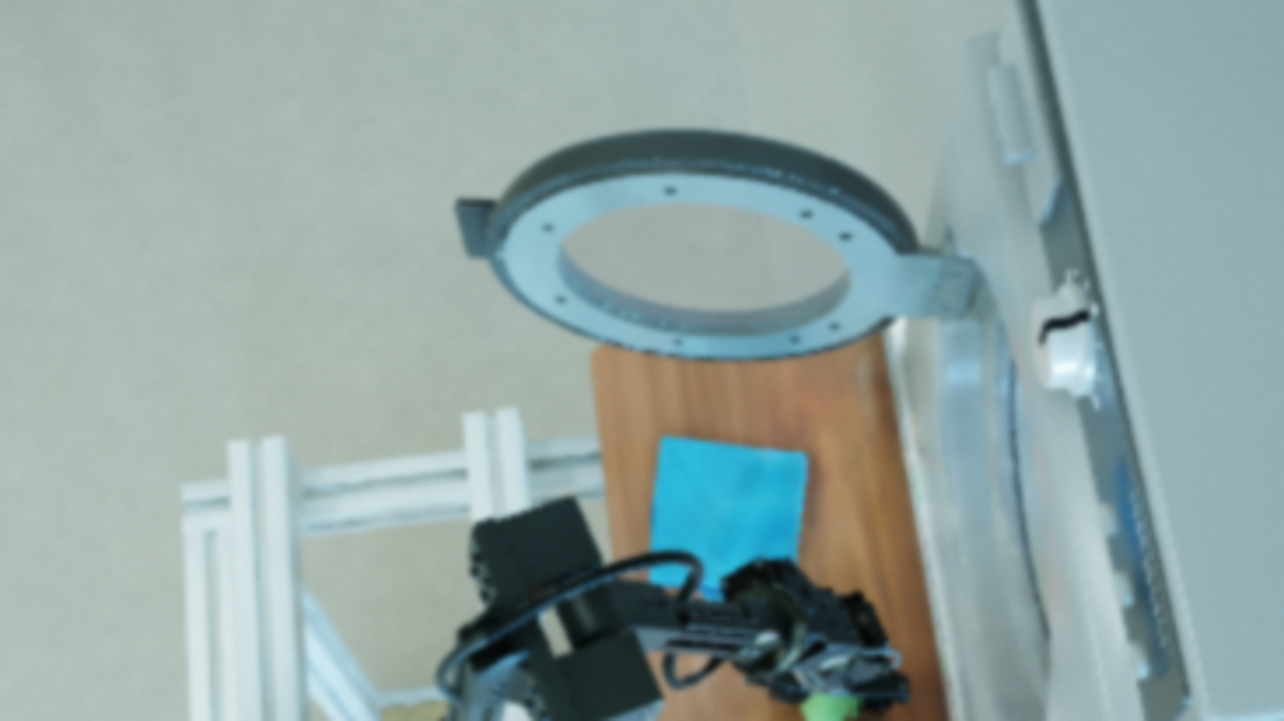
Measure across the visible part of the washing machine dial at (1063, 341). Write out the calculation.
Actual size ≈ 4.5 cm
Opposite edges: (1063, 287), (1063, 387)
Size in pixels = 387 − 287 = 100 px
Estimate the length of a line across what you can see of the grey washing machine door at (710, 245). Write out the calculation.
Actual size ≈ 26.6 cm
Opposite edges: (462, 245), (919, 245)
Size in pixels = 919 − 462 = 457 px
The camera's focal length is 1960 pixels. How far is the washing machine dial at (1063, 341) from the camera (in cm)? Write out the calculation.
Depth = focal length × actual size ÷ size in pixels = 1960 × 4.5 ÷ 100 = 88.2 cm
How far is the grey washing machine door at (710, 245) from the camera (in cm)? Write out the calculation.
Depth = focal length × actual size ÷ size in pixels = 1960 × 26.6 ÷ 457 = 114.1 cm
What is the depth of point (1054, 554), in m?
0.912
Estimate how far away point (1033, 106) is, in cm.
88.7
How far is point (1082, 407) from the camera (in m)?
0.884
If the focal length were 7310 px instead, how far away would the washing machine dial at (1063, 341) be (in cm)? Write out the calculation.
Depth = focal length × actual size ÷ size in pixels = 7310 × 4.5 ÷ 100 = 328.9 cm
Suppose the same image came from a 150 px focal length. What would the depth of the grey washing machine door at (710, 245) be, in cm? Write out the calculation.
Depth = focal length × actual size ÷ size in pixels = 150 × 26.6 ÷ 457 = 8.7 cm
